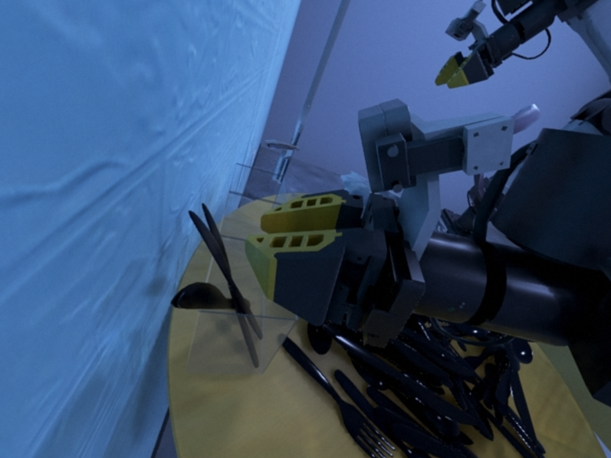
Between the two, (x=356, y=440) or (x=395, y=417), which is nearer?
(x=356, y=440)

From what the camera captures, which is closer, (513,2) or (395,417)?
(395,417)

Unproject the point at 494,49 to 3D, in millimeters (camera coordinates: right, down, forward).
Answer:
(383, -364, 454)

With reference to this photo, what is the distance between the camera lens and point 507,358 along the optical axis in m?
0.322

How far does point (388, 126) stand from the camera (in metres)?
0.108

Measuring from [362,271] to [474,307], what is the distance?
0.219 feet

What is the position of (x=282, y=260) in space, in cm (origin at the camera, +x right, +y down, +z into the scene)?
(-1.1, 1.6, 13.1)

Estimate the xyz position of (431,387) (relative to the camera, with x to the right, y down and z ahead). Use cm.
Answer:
(14.8, 18.2, 28.8)

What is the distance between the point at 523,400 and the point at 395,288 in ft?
1.007

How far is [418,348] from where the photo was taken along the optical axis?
0.981 feet

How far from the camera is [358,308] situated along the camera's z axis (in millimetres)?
148

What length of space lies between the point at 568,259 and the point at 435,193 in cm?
7.5

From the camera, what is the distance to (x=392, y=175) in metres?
0.106

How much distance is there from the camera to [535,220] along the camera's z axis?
4.82 inches

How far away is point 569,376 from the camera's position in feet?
1.932

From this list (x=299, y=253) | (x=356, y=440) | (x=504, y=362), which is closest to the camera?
(x=299, y=253)

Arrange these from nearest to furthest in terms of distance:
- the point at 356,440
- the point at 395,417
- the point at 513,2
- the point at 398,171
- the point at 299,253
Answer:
the point at 398,171 < the point at 299,253 < the point at 356,440 < the point at 395,417 < the point at 513,2

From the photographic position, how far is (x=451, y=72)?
563 millimetres

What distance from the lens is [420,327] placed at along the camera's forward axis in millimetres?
338

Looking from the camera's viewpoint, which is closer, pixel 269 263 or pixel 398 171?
pixel 398 171

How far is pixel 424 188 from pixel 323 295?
0.078m

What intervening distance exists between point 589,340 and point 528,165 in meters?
0.103

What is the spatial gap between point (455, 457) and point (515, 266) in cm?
21.4
